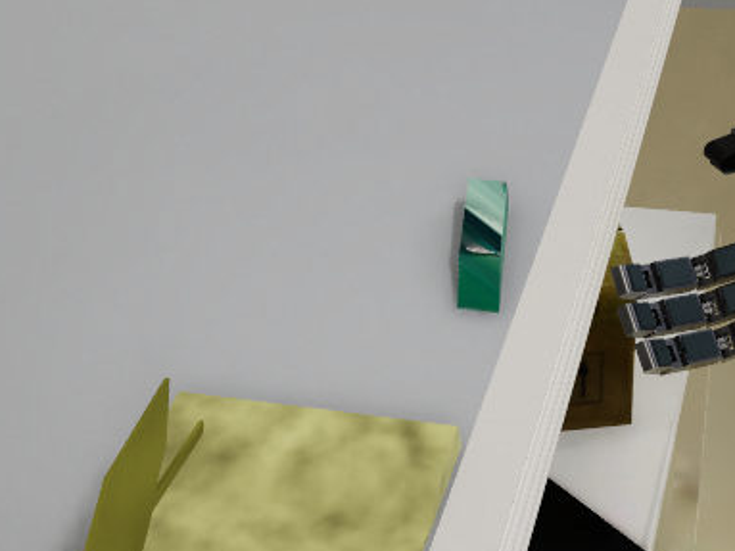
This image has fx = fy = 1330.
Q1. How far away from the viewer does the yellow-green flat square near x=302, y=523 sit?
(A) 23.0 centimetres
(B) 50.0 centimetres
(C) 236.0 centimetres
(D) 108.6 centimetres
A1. B

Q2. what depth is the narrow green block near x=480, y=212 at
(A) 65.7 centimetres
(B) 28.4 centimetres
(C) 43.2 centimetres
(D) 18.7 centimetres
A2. A

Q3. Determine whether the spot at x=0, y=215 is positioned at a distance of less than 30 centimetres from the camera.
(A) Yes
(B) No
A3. B

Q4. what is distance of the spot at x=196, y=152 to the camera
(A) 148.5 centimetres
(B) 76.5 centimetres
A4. B

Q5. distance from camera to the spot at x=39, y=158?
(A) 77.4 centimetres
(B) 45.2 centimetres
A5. A

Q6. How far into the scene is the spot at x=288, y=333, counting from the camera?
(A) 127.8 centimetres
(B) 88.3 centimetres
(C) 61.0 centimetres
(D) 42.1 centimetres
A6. C

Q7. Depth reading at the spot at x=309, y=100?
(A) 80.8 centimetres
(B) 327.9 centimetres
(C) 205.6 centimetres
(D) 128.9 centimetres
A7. A

